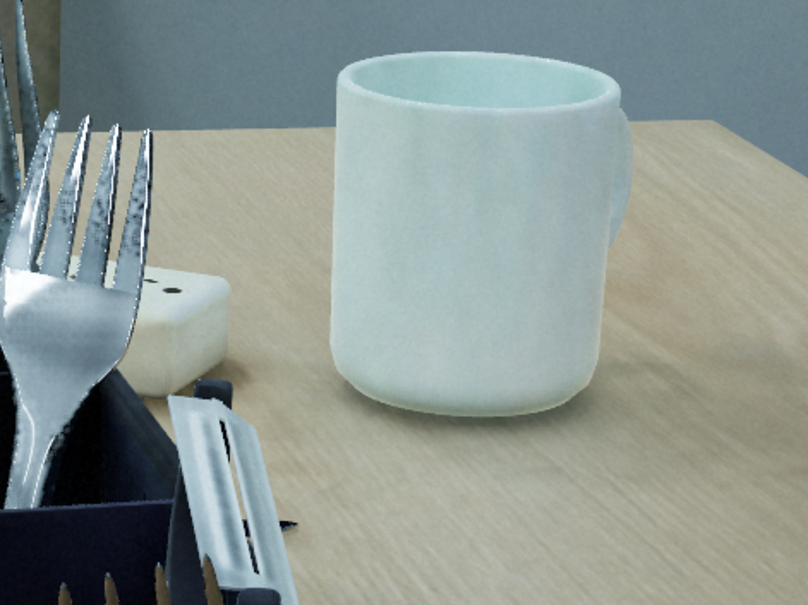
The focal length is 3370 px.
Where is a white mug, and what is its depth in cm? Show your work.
Pixel: (527, 220)
Edge pixels: (333, 230), (615, 238)
Span in pixels = sqrt((615 - 333)^2 + (238 - 230)^2) = 282 px
Real span ≈ 7.9 cm
Depth = focal length * real span / span in pixels = 3370 * 7.9 / 282 = 94.4 cm
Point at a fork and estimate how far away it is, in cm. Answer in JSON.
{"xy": [62, 331], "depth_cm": 57.6}
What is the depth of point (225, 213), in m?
1.142
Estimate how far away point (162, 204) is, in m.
1.150
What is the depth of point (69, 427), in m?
0.574
